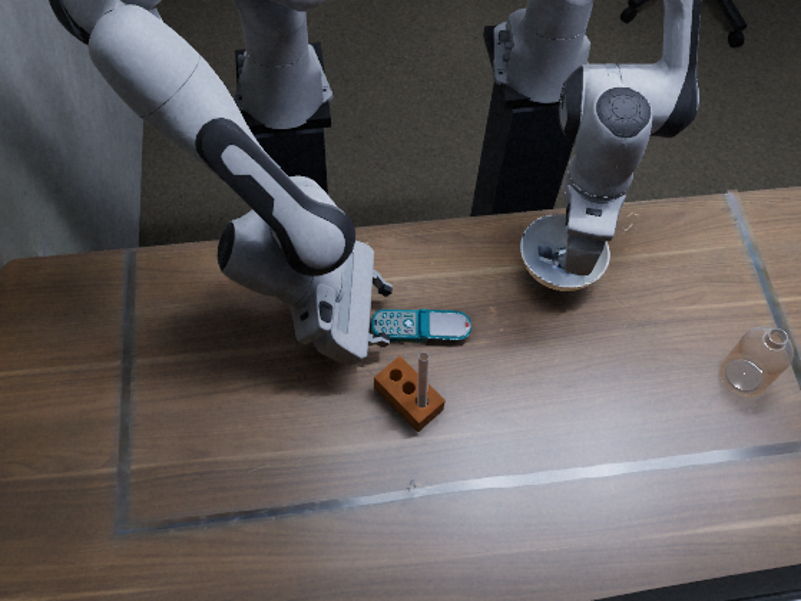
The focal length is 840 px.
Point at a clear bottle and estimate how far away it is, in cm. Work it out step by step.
Position in the image: (751, 366)
Endpoints: (737, 341), (776, 379)
Span in pixels = √((776 - 737)² + (379 - 341)²) = 54 px
Real span ≈ 7.5 cm
Depth = focal length × real span / span in pixels = 840 × 7.5 / 54 = 116.7 cm
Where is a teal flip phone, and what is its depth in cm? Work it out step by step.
Position in the image: (393, 326)
Endpoints: (371, 325), (471, 325)
Span in pixels = 471 - 371 = 100 px
Real span ≈ 15.8 cm
Depth = focal length × real span / span in pixels = 840 × 15.8 / 100 = 132.7 cm
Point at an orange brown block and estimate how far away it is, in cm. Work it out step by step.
Position in the image: (386, 375)
Endpoints: (383, 368), (433, 418)
Span in pixels = √((433 - 383)² + (418 - 368)²) = 71 px
Real span ≈ 10.4 cm
Depth = focal length × real span / span in pixels = 840 × 10.4 / 71 = 123.0 cm
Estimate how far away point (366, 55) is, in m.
2.906
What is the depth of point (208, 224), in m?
2.538
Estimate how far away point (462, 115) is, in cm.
274.7
